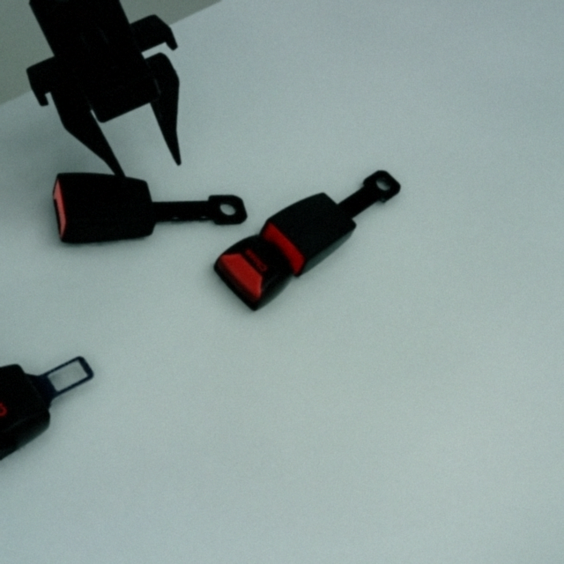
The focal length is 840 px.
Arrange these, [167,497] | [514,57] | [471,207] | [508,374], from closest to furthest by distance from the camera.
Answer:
[167,497] < [508,374] < [471,207] < [514,57]

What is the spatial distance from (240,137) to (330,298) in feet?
0.583

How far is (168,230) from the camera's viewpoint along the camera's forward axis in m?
0.682

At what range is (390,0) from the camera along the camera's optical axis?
931 mm

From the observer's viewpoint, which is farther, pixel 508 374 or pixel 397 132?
pixel 397 132

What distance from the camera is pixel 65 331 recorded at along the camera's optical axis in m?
0.609

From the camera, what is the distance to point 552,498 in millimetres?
645

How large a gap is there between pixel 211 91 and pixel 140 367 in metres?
0.297

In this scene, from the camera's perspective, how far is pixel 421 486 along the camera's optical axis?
62.1cm

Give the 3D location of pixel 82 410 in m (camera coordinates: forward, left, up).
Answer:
(0.581, 0.139, -0.089)

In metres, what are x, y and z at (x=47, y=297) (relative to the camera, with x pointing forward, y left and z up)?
(0.620, 0.174, -0.011)

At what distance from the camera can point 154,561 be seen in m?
0.540

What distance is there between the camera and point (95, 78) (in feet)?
1.633

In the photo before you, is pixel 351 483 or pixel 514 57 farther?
pixel 514 57

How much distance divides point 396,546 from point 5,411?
282 mm

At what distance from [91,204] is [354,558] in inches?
12.67

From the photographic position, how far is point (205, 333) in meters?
0.640
